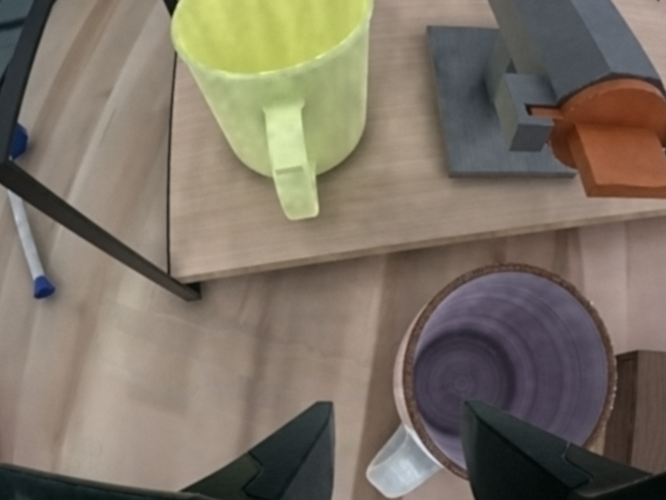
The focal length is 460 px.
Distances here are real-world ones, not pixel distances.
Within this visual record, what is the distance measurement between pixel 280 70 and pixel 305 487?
137 millimetres

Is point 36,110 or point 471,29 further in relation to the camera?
point 36,110

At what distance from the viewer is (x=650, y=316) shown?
249 millimetres

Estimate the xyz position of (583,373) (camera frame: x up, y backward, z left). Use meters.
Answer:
(-0.051, -0.167, -0.105)

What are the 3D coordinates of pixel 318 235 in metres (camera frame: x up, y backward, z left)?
(0.007, -0.236, 0.007)

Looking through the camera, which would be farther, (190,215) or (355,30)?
(190,215)

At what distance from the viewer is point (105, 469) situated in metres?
0.242

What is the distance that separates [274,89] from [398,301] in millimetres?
147

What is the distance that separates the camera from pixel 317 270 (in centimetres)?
27.4

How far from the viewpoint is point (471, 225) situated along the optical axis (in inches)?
9.14

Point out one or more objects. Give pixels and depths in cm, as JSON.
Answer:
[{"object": "yellow green mug", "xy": [302, 107], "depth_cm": 18.2}, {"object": "blue disc-ended rod", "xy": [45, 284], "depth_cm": 26.8}, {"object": "gray octagonal cylinder", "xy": [489, 97], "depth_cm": 24.6}]

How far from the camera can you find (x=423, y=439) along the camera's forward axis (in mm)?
144

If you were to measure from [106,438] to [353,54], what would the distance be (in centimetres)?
25.9

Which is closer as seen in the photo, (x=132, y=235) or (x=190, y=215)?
(x=190, y=215)

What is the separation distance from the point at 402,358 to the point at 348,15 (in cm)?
16.1

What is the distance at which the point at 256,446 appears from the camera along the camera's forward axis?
7.3cm

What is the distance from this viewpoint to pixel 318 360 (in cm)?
25.7

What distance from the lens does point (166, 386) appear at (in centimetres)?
25.7
